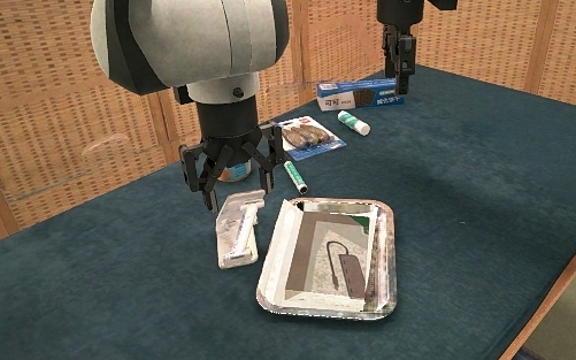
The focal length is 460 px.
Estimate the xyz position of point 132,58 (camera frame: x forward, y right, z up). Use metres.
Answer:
(0.397, -0.130, 0.103)

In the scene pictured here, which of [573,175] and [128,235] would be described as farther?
[573,175]

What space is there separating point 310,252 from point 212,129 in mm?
225

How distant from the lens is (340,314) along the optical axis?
58.6 cm

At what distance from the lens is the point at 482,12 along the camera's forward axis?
170.3cm

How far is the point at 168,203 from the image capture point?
84.9 centimetres

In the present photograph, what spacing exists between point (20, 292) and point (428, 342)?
562 millimetres

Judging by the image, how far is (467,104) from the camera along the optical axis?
3.706 feet

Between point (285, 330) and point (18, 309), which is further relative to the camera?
point (18, 309)

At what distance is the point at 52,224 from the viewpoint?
2.683 ft

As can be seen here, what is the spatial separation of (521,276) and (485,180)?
250mm

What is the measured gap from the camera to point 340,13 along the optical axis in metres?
1.585

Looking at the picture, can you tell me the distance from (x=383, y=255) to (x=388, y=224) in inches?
2.63

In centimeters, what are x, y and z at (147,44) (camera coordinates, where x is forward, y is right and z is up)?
(39.5, -11.7, 11.4)

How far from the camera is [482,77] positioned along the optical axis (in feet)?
6.025

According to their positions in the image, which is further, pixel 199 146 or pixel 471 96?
pixel 471 96

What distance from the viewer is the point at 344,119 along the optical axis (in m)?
1.060
